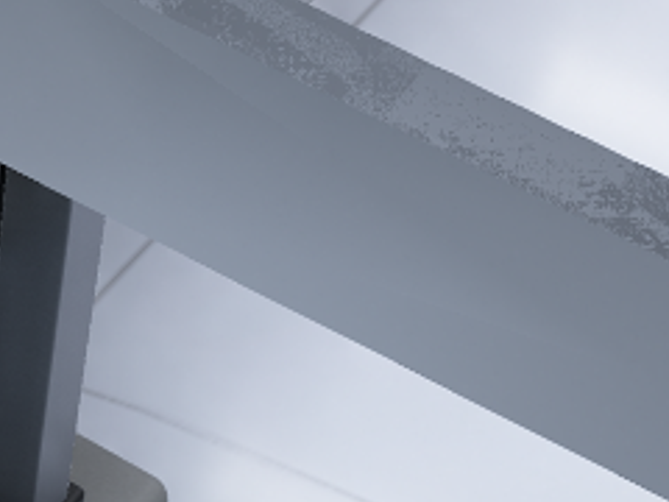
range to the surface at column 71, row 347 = 429 centimeters
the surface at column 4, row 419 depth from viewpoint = 438 centimeters
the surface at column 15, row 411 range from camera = 435 centimeters
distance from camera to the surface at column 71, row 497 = 458 centimeters
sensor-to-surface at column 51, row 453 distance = 443 centimeters
